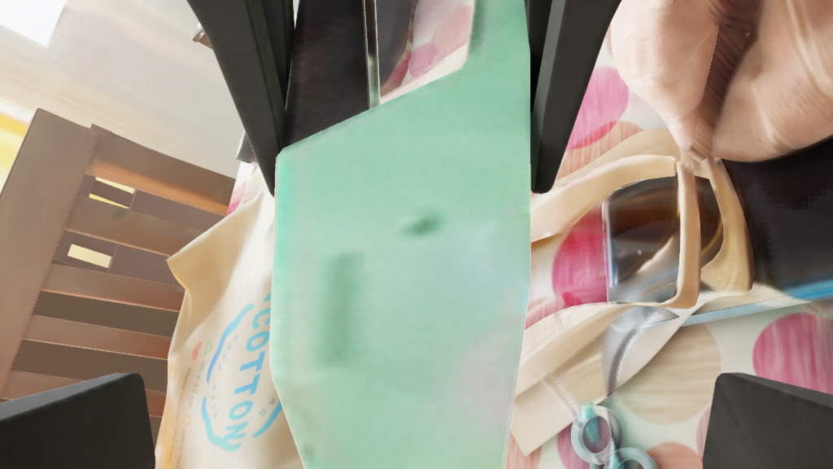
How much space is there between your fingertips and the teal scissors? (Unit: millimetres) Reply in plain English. 237mm.
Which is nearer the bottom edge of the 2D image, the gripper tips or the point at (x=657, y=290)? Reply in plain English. The gripper tips are nearer the bottom of the 2D image than the point at (x=657, y=290).
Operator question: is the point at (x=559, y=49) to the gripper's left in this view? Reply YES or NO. NO
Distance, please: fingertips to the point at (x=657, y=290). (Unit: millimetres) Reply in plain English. Around 239mm to the point at (x=657, y=290).
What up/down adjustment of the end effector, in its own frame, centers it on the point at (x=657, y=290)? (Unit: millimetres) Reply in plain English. You'd move 69mm down.
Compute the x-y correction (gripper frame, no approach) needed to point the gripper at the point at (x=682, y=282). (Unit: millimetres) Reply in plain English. Move 101mm right and 47mm down.
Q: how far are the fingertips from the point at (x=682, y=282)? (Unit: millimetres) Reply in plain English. Looks like 193mm.
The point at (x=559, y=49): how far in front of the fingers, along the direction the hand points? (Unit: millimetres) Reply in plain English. 39mm in the pointing direction.
